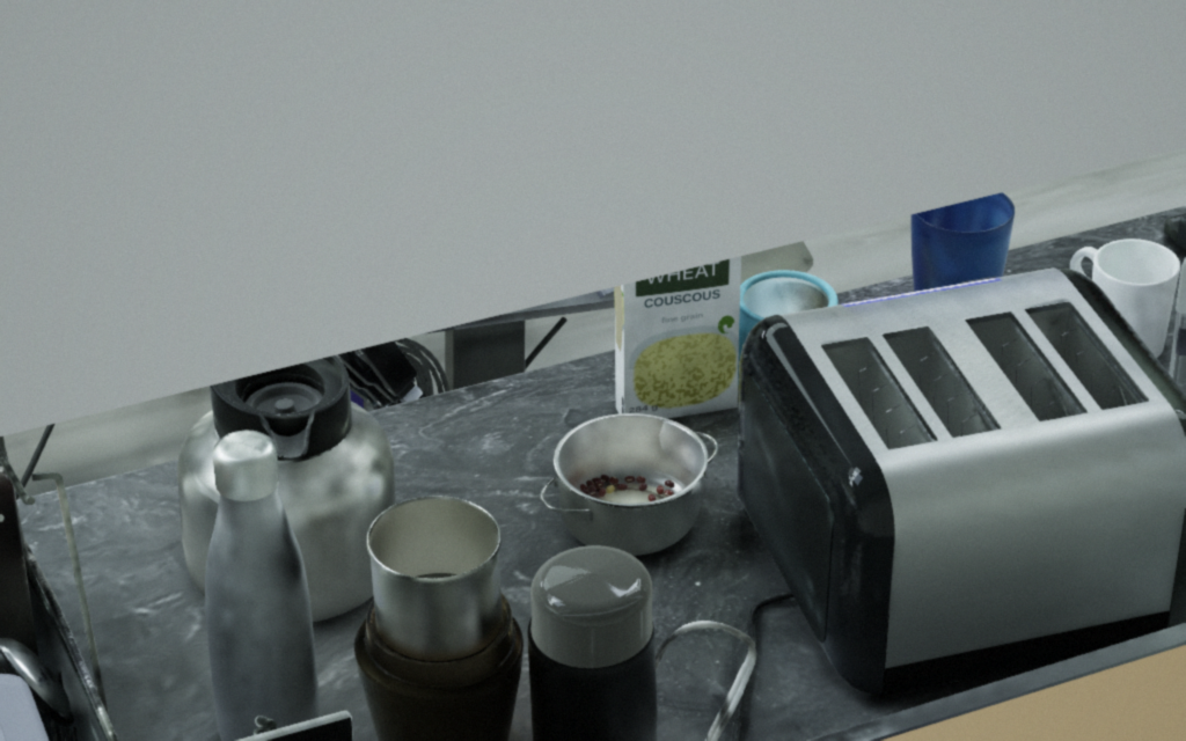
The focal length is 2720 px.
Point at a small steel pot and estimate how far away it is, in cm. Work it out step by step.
Pixel: (576, 460)
Opposite edges: (553, 458), (699, 504)
Span in the image = sqrt((699 - 553)**2 + (504 - 458)**2) = 153 px
Real span ~ 11.7 cm
Depth = focal length * real span / span in the image = 2720 * 11.7 / 153 = 208.0 cm
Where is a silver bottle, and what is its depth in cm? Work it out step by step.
Pixel: (278, 616)
Opposite edges: (206, 619), (311, 608)
Span in the image = sqrt((311 - 206)**2 + (619 - 608)**2) = 106 px
Real span ~ 7.0 cm
Depth = focal length * real span / span in the image = 2720 * 7.0 / 106 = 179.6 cm
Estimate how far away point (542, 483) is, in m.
2.15
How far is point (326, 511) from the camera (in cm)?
195.9
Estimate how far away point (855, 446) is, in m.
1.88
